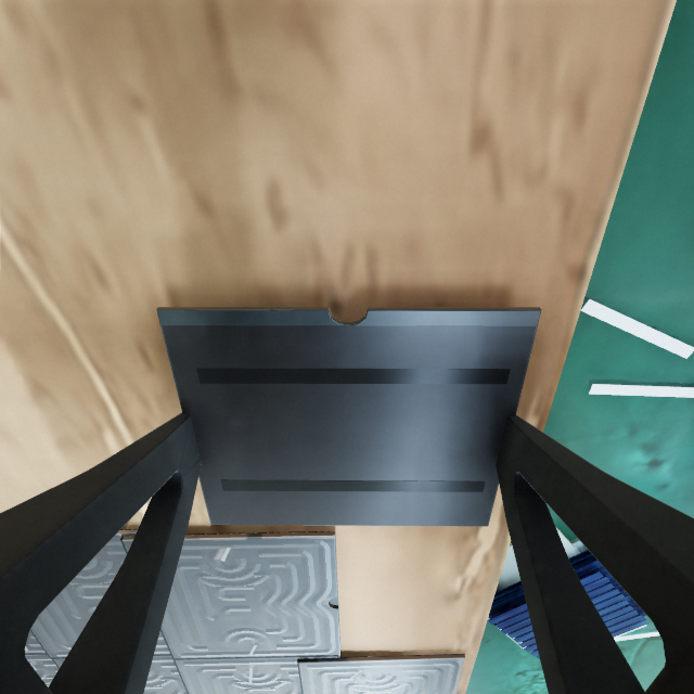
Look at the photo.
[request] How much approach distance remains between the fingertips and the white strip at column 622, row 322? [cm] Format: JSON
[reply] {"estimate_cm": 6.4}
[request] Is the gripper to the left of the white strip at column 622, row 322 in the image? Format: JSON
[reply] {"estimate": true}
